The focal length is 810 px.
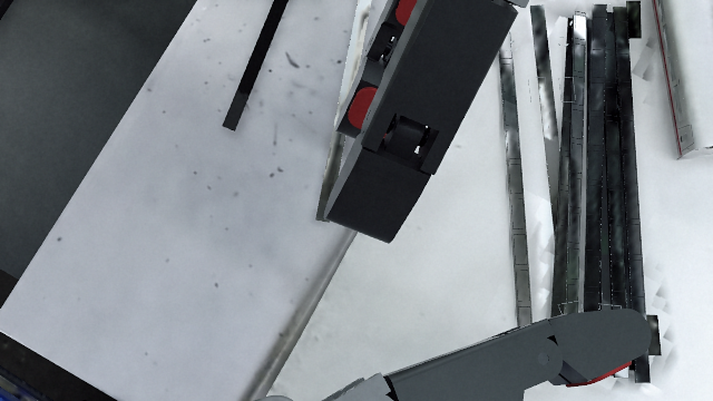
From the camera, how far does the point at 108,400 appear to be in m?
1.30

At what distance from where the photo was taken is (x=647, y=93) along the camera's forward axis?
577mm

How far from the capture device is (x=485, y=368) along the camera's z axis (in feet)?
1.29

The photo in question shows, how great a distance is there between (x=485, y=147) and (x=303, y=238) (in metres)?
0.14

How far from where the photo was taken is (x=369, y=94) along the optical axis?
0.52 m

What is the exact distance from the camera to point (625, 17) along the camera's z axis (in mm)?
584

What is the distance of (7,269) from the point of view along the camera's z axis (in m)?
0.93

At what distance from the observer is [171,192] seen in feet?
1.92

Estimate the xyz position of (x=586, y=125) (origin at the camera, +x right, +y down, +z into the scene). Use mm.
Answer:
(162, -53, 573)

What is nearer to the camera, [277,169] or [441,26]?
[441,26]

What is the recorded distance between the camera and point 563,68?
581 mm

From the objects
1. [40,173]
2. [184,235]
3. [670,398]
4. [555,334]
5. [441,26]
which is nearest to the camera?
[441,26]

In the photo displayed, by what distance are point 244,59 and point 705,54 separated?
0.32 m

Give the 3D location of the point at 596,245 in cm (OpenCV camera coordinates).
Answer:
(16.3, 3.1, 55.2)

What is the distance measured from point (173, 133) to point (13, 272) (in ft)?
1.45

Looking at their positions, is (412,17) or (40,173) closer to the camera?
(412,17)

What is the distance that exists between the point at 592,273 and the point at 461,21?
0.25m
